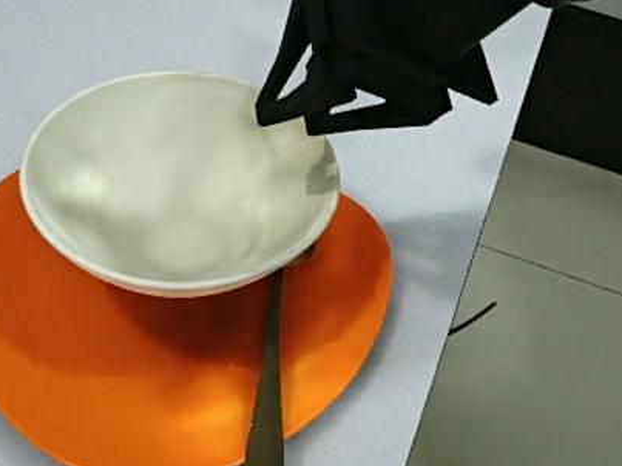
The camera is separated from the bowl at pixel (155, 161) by 0.52 meters.
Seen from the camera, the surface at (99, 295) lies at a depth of 0.48 meters.
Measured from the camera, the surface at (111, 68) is 0.63 meters away.
